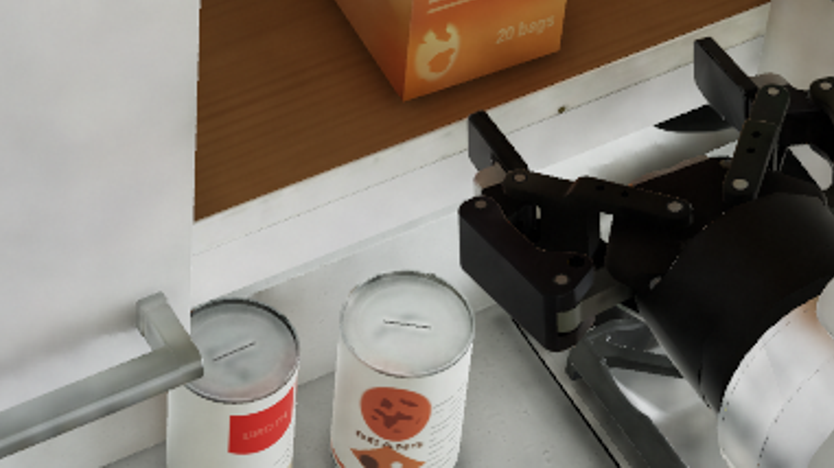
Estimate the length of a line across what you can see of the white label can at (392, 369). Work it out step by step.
True span ≈ 7.2 cm
Edges: (337, 365), (468, 375)
Span in the image = √((468 - 337)² + (375 - 365)²) = 131 px
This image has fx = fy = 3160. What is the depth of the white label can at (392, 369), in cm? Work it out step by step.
Distance from the camera = focal length × true span / span in the image = 3160 × 7.2 / 131 = 173.7 cm
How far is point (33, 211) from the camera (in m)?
1.110
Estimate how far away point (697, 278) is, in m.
1.037
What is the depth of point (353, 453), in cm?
176.7
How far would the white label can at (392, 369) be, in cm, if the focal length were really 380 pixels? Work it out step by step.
Distance from the camera = focal length × true span / span in the image = 380 × 7.2 / 131 = 20.9 cm
